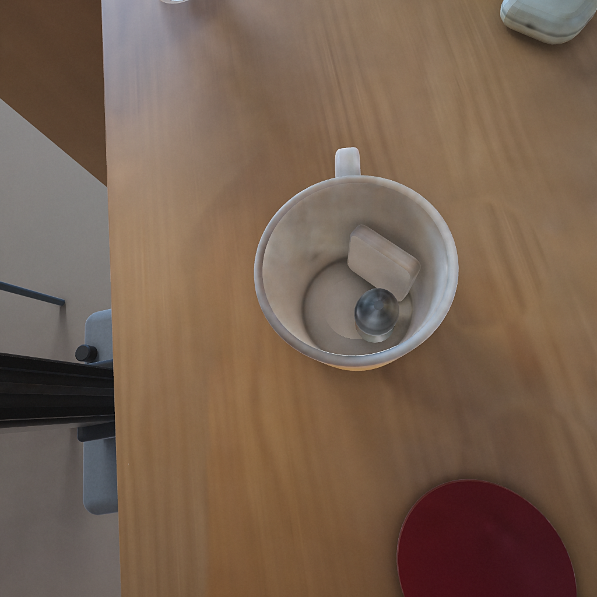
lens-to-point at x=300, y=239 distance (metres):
0.20
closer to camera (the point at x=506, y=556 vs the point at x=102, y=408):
point at x=506, y=556
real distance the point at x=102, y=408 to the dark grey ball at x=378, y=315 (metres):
0.64
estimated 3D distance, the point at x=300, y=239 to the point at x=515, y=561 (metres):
0.20
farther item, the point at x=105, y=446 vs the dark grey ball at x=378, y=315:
point at x=105, y=446
